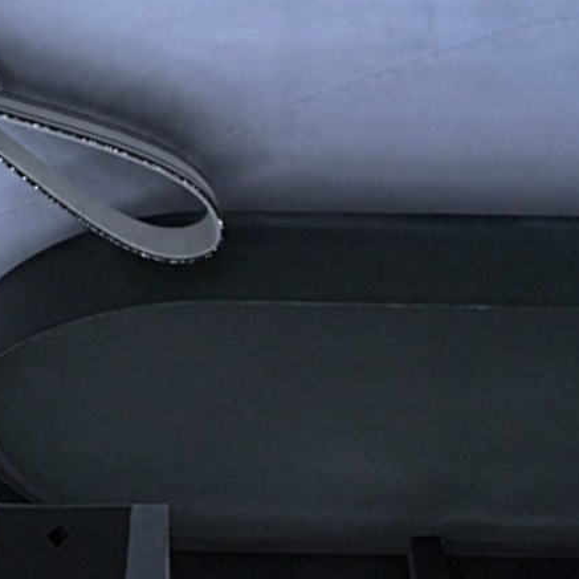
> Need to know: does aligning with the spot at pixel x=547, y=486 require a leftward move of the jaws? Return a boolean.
false
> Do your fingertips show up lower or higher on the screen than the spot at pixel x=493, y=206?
lower
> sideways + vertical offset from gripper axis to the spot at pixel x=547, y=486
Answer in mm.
right by 128 mm, down by 105 mm
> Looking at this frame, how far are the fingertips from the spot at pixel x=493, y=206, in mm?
~137 mm
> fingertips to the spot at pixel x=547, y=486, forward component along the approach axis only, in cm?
~13.1 cm
